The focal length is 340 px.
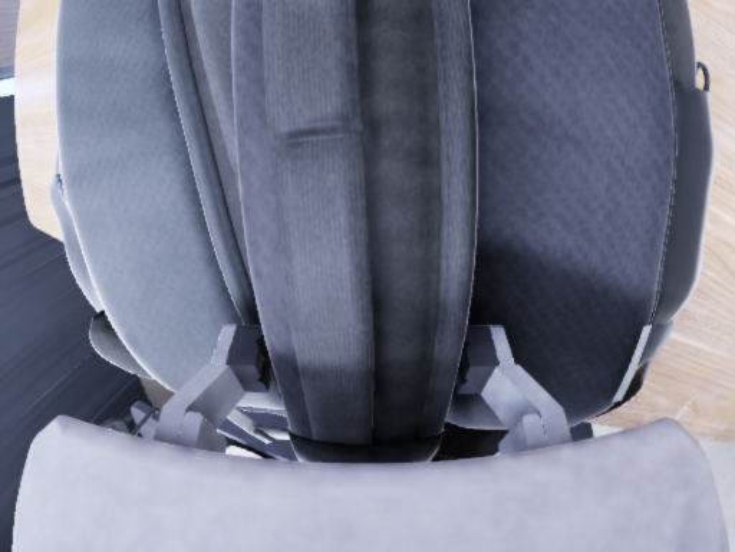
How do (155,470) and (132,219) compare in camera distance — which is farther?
(132,219)

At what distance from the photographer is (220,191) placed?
4.19 inches

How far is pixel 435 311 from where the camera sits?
0.090m

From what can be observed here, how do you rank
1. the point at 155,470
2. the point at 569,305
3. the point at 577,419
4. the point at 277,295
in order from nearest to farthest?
1. the point at 155,470
2. the point at 277,295
3. the point at 569,305
4. the point at 577,419

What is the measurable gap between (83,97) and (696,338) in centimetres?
44.1

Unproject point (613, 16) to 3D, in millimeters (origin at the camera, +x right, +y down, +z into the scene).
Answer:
(72, -76, 62)

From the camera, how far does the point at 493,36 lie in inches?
3.15

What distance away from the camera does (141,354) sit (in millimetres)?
152

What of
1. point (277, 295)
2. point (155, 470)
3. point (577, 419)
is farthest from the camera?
point (577, 419)

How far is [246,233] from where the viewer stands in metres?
0.086

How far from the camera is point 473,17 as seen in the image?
7.9cm

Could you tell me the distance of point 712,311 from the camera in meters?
0.182

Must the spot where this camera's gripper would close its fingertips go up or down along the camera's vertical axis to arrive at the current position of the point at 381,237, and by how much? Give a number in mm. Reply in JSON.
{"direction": "up", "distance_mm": 29}

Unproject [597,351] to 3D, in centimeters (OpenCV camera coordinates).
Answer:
(9.1, 3.0, 11.3)

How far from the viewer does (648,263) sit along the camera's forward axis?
9.2cm

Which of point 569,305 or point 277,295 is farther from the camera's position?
point 569,305

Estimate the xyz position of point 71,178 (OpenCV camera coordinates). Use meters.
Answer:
(-0.139, -0.045, 0.114)

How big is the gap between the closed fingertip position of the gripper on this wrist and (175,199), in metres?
0.089

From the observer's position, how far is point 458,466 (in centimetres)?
6.6

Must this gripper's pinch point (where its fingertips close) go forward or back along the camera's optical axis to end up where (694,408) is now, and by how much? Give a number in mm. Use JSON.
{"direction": "forward", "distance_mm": 109}

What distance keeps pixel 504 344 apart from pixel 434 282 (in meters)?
0.035

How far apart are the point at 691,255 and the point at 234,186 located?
174 millimetres

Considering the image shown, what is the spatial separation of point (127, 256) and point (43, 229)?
0.471 m

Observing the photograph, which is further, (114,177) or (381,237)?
(114,177)

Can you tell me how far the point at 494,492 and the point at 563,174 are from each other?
90mm

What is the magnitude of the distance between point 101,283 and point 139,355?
44 millimetres

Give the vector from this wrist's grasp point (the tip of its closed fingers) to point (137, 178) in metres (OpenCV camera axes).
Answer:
(-0.093, -0.059, 0.002)
